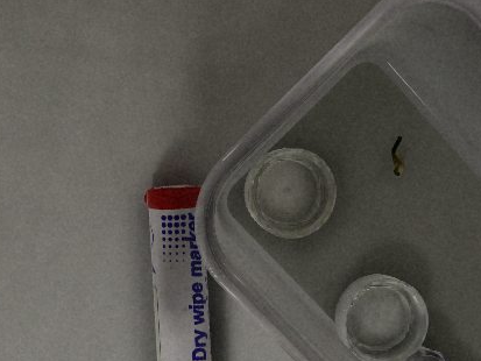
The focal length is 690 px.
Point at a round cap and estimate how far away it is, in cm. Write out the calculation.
Pixel: (289, 179)
Opposite edges: (244, 193), (336, 193)
Size in pixels = 336 - 244 = 92 px
Actual size ≈ 3.3 cm
Distance = focal length * actual size / size in pixels = 690 * 3.3 / 92 = 24.8 cm
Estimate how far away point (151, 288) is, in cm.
24.9
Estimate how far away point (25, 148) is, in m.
0.24
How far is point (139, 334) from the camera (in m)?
0.25
